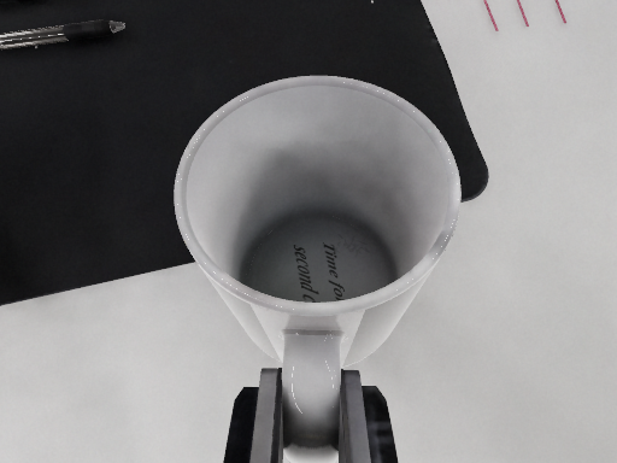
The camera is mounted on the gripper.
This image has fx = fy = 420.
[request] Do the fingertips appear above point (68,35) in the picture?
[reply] No.
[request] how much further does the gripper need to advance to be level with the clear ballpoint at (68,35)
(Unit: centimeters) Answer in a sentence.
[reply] Looking down the gripper's axis, the fingertips are behind the clear ballpoint at (68,35) by 23.2 cm.
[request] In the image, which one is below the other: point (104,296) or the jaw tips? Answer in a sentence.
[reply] In the image, the jaw tips are below point (104,296).
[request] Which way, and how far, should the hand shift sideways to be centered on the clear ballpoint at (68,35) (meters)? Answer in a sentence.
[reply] The TCP must translate sideways to align with the clear ballpoint at (68,35), by 0.166 m left.
